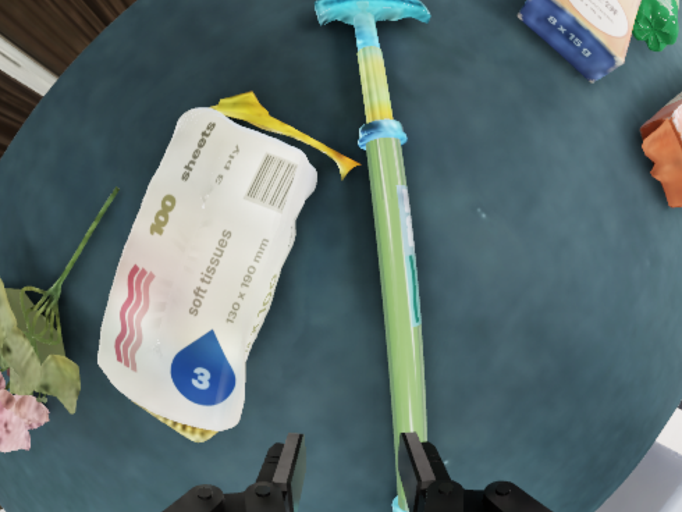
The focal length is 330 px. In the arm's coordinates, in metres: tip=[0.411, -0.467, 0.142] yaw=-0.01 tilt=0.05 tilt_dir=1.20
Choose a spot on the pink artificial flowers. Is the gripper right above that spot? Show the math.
Pink artificial flowers: at (16, 334)
Where the gripper would land: (347, 385)
Gap right in the image ≈ -0.241 m
Gap up in the image ≈ 0.022 m
Image right, in the arm's axes = (cos(yaw), sin(yaw)) = (cos(-0.01), sin(-0.01)) = (1.000, -0.010)
Image up, in the arm's axes = (-sin(yaw), cos(yaw)) = (0.010, 1.000)
Move = gap right × image right + gap up × image up = -0.241 × (1.000, -0.010) + 0.022 × (0.010, 1.000) = (-0.241, 0.024) m
Goal = tip + move = (0.411, -0.467) + (-0.241, 0.024) = (0.170, -0.443) m
Length of the move = √((-0.241)² + 0.024²) = 0.242 m
Lined up (within 0.02 m)? 0.242 ≥ 0.02, so no
